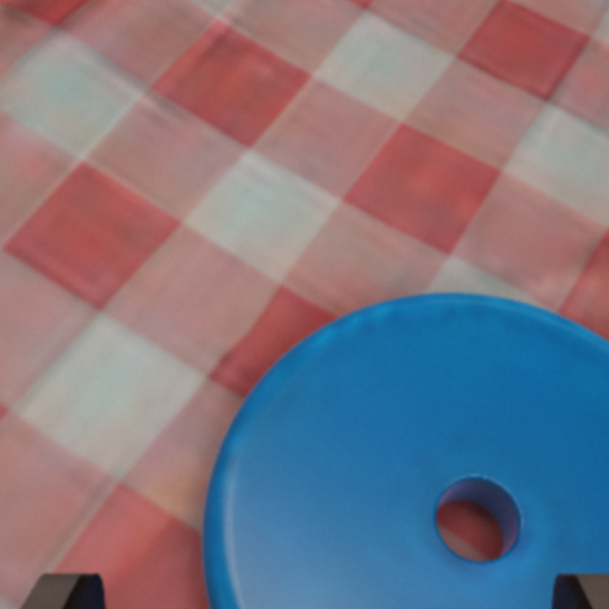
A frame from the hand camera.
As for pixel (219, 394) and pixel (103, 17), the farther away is pixel (103, 17).
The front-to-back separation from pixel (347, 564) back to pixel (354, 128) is 7.7 centimeters.
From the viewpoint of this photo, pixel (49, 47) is 24.2 centimeters away.
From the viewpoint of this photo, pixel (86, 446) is 18.9 centimeters away.
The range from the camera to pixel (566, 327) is 18.7 centimeters.
